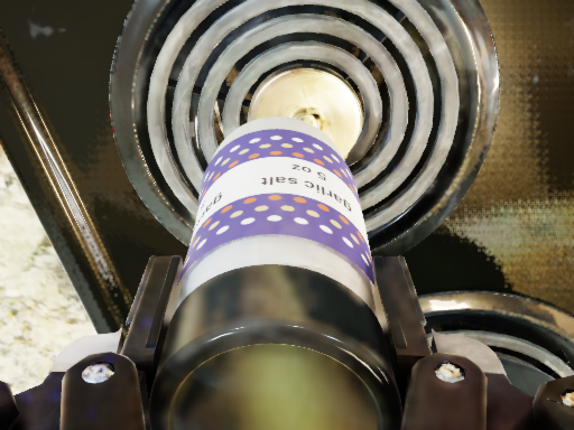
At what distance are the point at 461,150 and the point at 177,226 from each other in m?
0.150

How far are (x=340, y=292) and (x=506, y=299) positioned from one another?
0.275 m

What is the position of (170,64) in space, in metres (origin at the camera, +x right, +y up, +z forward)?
(-0.053, 0.068, 0.301)

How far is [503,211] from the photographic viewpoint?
1.150ft

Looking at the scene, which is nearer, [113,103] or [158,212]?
[113,103]

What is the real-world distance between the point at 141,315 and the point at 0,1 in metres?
0.229

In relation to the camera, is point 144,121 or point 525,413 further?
point 144,121

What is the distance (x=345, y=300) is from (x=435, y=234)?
24.5 cm

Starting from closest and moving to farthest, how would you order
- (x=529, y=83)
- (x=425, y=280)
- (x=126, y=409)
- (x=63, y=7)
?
(x=126, y=409)
(x=63, y=7)
(x=529, y=83)
(x=425, y=280)

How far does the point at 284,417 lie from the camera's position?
11.6cm

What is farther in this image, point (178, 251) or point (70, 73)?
point (178, 251)

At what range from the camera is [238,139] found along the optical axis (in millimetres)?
190

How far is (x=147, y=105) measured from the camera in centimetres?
31.0

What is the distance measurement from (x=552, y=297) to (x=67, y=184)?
271 millimetres

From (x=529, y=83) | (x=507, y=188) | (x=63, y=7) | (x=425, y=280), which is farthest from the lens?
(x=425, y=280)

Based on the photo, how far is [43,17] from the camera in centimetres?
30.1

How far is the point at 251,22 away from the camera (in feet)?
1.110

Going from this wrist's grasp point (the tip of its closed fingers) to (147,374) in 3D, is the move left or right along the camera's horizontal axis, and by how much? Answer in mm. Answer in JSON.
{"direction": "left", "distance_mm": 22}

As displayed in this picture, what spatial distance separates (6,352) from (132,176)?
196 mm

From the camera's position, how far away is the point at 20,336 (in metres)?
0.442

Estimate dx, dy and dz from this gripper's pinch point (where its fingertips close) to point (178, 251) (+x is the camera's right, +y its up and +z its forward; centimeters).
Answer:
(-5.6, -0.2, 20.2)

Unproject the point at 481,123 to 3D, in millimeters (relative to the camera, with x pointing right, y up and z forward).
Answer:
(95, 45, 324)

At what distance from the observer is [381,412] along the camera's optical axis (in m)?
0.114

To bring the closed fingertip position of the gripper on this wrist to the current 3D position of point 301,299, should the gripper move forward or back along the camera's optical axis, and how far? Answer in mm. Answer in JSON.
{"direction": "back", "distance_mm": 40}

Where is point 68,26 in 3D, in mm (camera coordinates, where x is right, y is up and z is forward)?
(-100, 86, 303)

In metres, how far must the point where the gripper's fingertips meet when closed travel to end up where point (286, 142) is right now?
0.045

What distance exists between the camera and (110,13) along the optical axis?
30.1 cm
